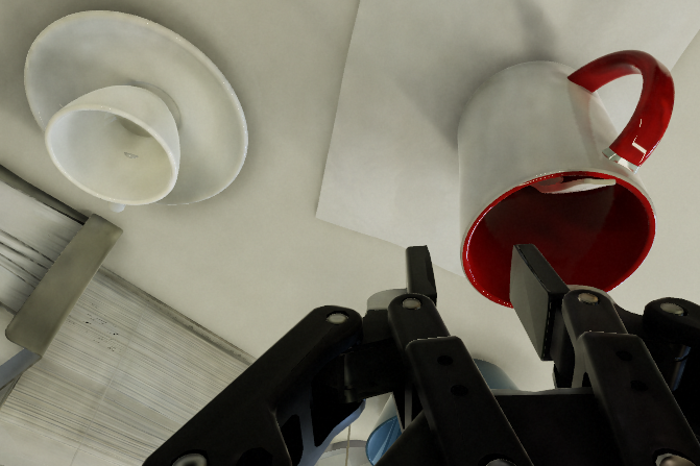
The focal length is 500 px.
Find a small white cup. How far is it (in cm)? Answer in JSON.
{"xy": [116, 121], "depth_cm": 29.2}
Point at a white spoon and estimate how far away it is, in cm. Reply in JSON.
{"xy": [586, 184], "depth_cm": 18.0}
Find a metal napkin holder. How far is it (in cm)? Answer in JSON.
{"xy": [22, 332], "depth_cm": 28.3}
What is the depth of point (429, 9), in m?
0.26
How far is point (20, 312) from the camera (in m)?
0.29
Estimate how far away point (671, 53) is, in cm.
27.7
